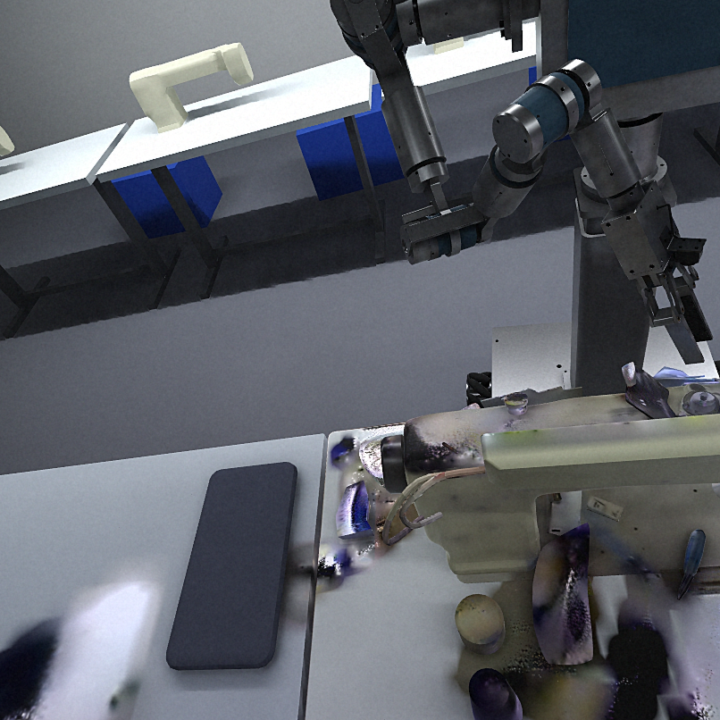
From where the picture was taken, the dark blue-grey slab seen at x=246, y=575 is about 82 cm away.
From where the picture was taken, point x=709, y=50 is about 71 cm away.
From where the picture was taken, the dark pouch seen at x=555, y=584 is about 70 cm away.
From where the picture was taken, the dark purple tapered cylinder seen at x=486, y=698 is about 59 cm away.
